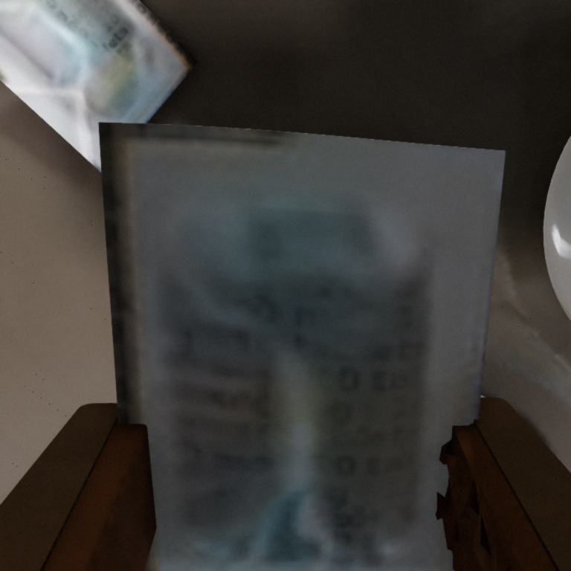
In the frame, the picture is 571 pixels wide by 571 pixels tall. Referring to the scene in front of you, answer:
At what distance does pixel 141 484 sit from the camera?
0.198 ft

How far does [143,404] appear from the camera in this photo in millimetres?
62

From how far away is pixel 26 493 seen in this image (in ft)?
0.170

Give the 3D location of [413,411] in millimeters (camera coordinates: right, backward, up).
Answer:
(12, -61, -12)

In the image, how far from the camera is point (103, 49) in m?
0.150

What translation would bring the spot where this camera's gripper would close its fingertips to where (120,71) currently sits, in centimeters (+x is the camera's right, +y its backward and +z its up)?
(-3.9, -8.4, 6.8)

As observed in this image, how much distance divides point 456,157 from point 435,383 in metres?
0.021

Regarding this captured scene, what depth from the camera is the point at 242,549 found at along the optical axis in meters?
0.066

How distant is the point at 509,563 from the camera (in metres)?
0.046

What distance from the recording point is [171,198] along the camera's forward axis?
5.6 cm

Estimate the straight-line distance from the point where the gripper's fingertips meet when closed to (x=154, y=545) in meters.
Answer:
0.017

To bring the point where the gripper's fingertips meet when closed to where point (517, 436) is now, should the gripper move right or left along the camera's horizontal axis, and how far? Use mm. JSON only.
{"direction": "right", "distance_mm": 20}

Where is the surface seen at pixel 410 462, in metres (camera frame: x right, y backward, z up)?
(0.012, -0.063, -0.017)

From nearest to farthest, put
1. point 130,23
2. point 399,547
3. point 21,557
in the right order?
1. point 21,557
2. point 399,547
3. point 130,23

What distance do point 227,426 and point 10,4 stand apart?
0.128m

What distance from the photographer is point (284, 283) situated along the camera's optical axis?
0.185ft

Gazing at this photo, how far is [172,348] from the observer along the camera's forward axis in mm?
60

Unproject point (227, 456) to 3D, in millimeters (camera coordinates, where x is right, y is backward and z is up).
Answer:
(-6, -62, -16)

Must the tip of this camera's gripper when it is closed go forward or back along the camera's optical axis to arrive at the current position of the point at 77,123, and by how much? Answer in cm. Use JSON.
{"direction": "forward", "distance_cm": 8.9}

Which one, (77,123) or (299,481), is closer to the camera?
(299,481)

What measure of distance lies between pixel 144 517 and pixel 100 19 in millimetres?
123

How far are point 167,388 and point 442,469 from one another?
2.8 centimetres

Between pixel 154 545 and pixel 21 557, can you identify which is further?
pixel 154 545

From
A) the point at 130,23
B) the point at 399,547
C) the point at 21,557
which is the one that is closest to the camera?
the point at 21,557

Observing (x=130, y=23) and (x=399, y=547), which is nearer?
(x=399, y=547)
